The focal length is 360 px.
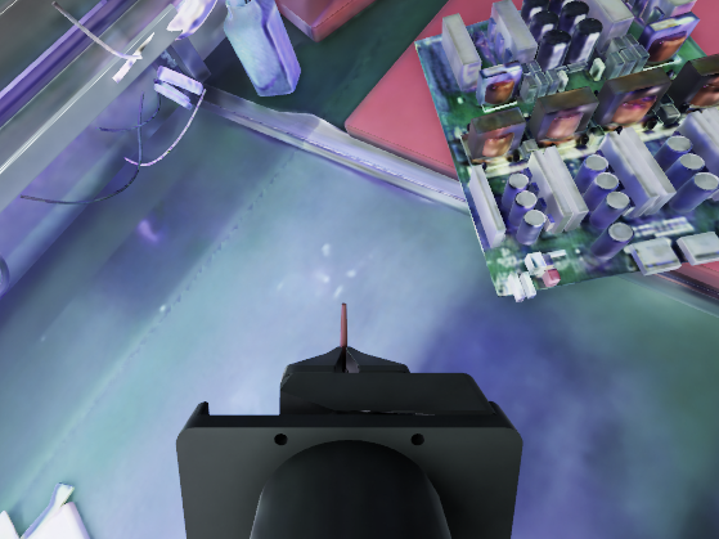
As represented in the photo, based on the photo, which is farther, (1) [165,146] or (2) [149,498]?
(1) [165,146]

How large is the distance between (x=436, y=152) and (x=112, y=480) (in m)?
0.48

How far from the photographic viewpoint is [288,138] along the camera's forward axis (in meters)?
0.49

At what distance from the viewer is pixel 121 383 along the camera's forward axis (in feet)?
1.30

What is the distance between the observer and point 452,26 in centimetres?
40.6

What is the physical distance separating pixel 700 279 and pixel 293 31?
614mm

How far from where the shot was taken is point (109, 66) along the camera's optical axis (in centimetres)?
22.6

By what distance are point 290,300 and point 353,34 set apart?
0.43 m

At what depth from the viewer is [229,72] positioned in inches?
22.31

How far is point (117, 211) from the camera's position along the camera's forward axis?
0.50m

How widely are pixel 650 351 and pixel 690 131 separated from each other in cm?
18.7

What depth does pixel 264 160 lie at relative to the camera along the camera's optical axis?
0.48m

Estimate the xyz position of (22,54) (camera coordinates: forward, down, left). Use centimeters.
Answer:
(18.6, -12.1, 18.9)

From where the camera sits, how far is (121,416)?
38.3 centimetres

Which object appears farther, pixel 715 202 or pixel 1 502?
pixel 1 502

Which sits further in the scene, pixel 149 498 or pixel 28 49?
pixel 149 498

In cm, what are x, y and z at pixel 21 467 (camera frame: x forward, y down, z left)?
(38.2, 21.4, 37.0)
